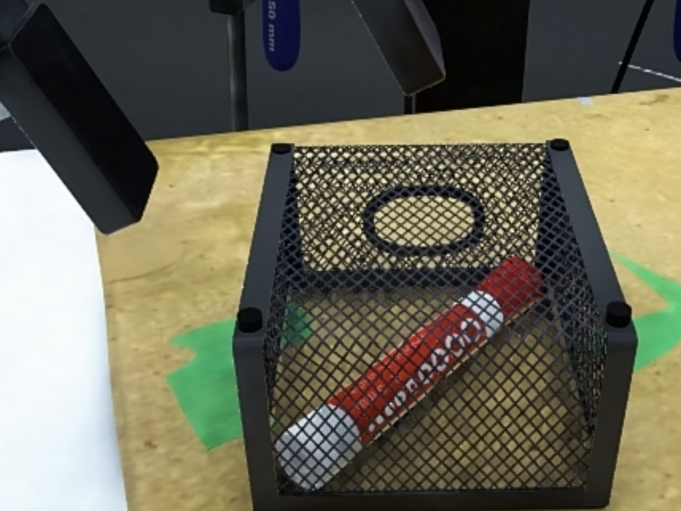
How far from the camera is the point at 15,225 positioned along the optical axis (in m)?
0.42

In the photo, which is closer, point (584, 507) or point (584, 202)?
point (584, 507)

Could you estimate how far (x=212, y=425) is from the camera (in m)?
0.32

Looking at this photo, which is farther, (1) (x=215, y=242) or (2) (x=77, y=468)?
(1) (x=215, y=242)

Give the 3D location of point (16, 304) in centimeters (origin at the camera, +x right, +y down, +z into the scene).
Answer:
(-11.6, 1.8, 37.1)

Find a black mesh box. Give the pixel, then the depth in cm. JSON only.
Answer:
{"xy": [277, 241], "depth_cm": 28.8}

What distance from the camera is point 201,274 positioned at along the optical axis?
15.15 inches

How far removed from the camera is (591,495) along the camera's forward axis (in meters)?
0.28

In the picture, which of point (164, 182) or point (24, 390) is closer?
point (24, 390)

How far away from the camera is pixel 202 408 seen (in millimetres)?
322

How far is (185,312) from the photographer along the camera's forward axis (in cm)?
36.5

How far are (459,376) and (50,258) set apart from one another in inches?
7.94

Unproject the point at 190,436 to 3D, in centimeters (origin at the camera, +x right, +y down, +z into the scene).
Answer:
(-4.5, 5.5, 31.1)

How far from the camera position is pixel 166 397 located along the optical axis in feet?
1.07

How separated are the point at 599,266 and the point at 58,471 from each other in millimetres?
166

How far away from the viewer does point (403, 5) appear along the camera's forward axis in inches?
6.06

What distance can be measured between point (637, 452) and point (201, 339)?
0.15 meters

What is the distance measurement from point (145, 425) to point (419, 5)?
0.624ft
